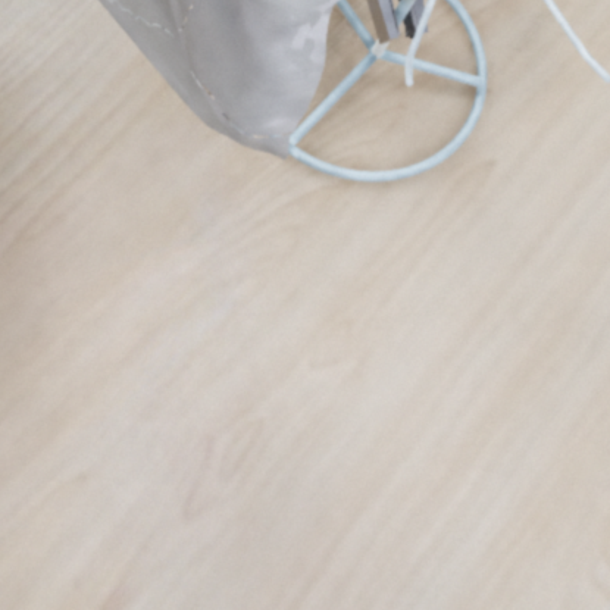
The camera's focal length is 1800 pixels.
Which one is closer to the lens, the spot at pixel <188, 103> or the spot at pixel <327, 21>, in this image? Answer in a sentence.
In the comparison between the spot at pixel <188, 103> and the spot at pixel <327, 21>, the closer to the camera is the spot at pixel <327, 21>.
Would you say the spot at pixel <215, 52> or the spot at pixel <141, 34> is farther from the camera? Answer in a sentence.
Between the spot at pixel <215, 52> and the spot at pixel <141, 34>, the object deeper in the scene is the spot at pixel <141, 34>.
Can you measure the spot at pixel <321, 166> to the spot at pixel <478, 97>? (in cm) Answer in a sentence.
The direct distance between the spot at pixel <321, 166> and the spot at pixel <478, 97> works out to 9.9 centimetres.
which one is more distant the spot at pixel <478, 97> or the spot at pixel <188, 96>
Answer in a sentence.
Of the pair the spot at pixel <478, 97> and the spot at pixel <188, 96>, the one farther out is the spot at pixel <478, 97>.
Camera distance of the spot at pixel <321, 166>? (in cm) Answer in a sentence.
The range from the camera to the spot at pixel <321, 166> is 93.0 centimetres.
